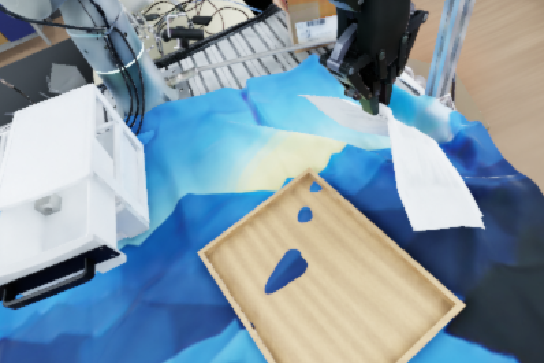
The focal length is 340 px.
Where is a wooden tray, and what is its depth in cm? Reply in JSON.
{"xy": [354, 308], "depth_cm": 50.5}
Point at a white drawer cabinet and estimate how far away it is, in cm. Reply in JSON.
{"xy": [41, 262], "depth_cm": 46.4}
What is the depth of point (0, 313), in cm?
64.7
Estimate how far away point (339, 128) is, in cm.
71.1
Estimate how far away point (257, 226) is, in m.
0.619
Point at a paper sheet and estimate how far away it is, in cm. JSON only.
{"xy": [449, 197], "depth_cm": 46.9}
